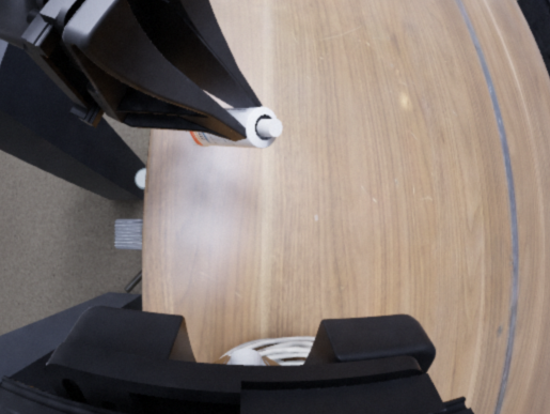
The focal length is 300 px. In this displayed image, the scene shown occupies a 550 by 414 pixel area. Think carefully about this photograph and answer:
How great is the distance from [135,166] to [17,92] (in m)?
0.672

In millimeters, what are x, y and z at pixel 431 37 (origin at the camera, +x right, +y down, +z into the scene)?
(232, -242, 352)

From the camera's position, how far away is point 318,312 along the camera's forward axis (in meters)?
0.276

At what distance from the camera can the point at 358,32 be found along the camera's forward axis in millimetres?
327

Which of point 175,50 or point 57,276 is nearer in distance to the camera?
point 175,50

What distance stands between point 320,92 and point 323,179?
0.095 meters

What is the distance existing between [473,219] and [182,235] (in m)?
0.338

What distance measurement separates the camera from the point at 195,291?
25.8cm

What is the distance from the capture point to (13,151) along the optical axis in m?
0.420

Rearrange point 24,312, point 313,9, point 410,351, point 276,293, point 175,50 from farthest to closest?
1. point 24,312
2. point 313,9
3. point 276,293
4. point 175,50
5. point 410,351

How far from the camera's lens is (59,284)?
0.976 meters

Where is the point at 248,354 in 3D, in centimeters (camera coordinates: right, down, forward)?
(-1.3, 7.5, 14.1)

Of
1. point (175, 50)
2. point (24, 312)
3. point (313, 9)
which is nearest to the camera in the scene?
point (175, 50)

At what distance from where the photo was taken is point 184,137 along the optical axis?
27.3cm

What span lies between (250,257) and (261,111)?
0.147m

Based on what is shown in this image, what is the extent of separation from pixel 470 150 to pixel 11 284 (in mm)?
1563

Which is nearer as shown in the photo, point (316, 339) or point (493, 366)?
point (316, 339)

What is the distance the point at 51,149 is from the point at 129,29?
0.507 m

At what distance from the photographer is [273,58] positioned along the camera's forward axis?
0.300 m

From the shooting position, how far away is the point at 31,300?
93.9 cm

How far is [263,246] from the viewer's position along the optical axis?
27.4cm

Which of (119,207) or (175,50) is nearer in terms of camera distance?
(175,50)

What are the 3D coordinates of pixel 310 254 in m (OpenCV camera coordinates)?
(0.033, 0.044, 0.281)
